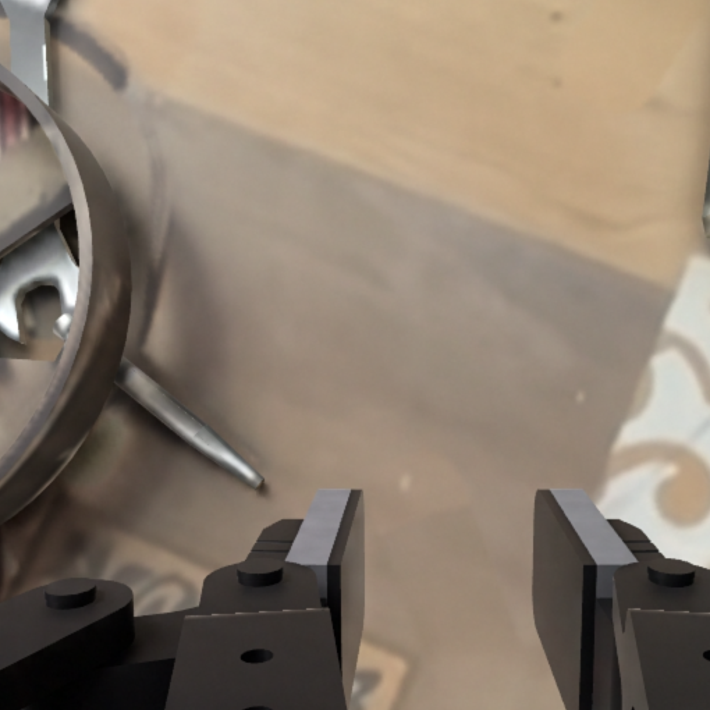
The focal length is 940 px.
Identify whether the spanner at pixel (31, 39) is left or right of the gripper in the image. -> Left
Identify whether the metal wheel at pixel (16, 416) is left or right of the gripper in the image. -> Left
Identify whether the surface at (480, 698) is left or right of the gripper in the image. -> Right
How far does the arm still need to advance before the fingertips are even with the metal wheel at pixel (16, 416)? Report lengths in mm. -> About 116 mm
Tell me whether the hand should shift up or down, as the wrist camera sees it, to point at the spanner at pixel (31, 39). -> Up
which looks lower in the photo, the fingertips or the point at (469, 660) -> The point at (469, 660)
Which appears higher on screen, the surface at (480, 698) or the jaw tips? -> The jaw tips
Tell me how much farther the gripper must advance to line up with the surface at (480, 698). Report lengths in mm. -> About 95 mm
